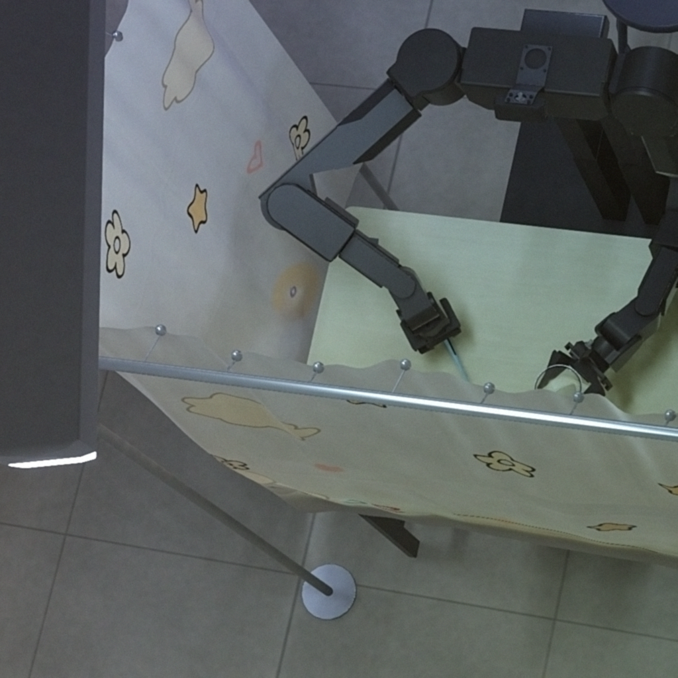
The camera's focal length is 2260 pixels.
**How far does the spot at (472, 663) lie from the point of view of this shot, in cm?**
Approx. 496 cm

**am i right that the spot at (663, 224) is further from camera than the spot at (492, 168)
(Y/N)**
N

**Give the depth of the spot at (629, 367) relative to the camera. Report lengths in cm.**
Approx. 429 cm

